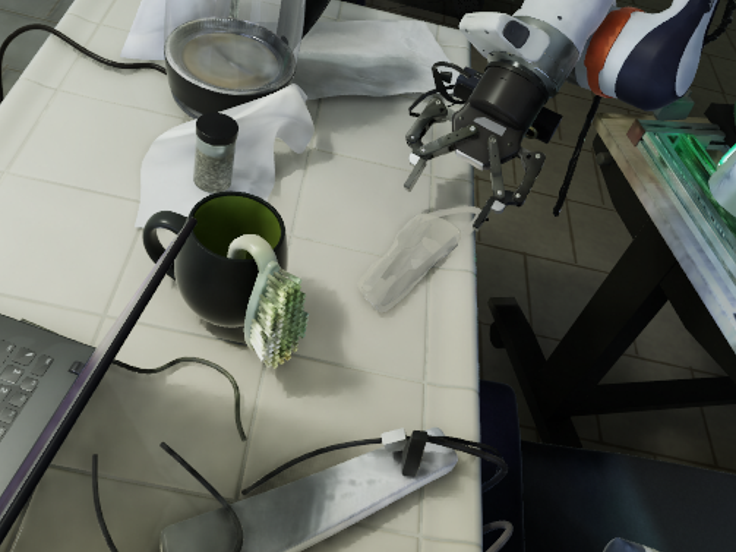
Pixel (x=602, y=276) vs the clear packaged utensils located at (x=391, y=277): is the first one nearer the camera? Return JSON. -> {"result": false}
I want to know how far the small shaker jar located at (x=217, y=180) is from the camera. Give it in inches. Return JSON. -> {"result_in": 31.6}
Tell me how far into the scene pixel (x=31, y=324) sits, measured from the camera. Give it in inches. Return JSON. -> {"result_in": 25.8}
Pixel (x=489, y=191) and pixel (x=629, y=201): which of them is farther from the lens? Return JSON. -> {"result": "pixel (x=489, y=191)"}
Which object lies further away from the lens, pixel (x=603, y=491) or pixel (x=160, y=322)? Return JSON. -> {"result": "pixel (x=603, y=491)"}
Distance from the clear packaged utensils located at (x=391, y=277) to pixel (x=489, y=191)? Give it in inches. Return JSON. -> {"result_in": 67.7}
